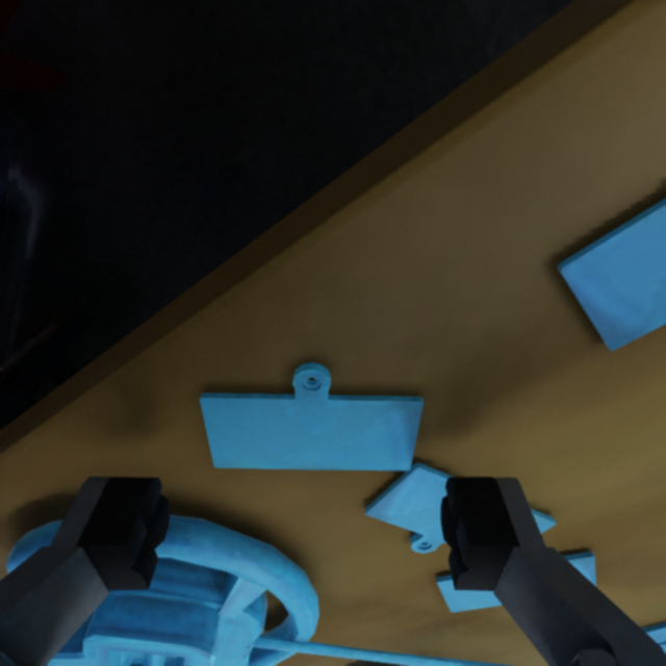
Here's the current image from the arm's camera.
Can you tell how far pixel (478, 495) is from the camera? 93 millimeters
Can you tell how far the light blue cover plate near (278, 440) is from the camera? 112 millimeters
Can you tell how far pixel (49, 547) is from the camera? 83 millimeters
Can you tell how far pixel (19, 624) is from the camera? 76 millimeters
